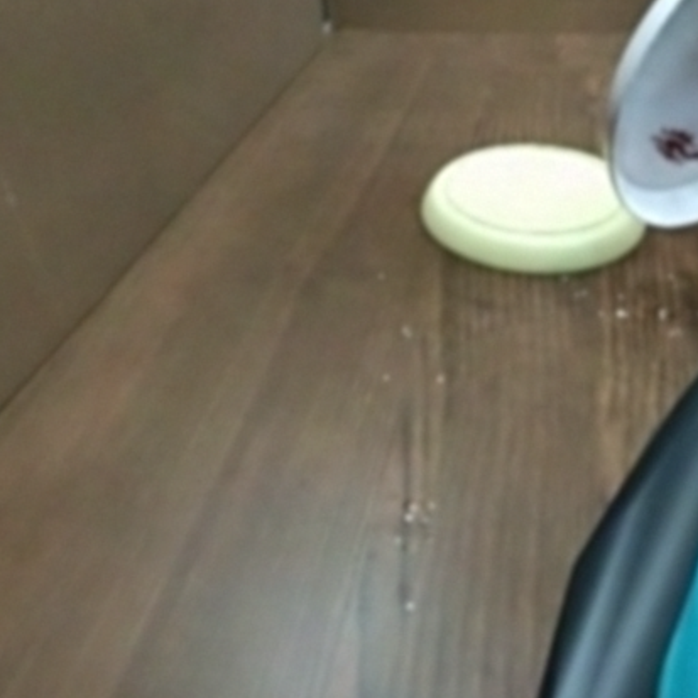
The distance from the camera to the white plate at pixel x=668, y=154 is 386 mm.
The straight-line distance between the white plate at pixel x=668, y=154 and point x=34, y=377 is 430 mm.
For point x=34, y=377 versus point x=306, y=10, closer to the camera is point x=34, y=377.
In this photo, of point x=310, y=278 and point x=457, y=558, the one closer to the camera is point x=457, y=558.
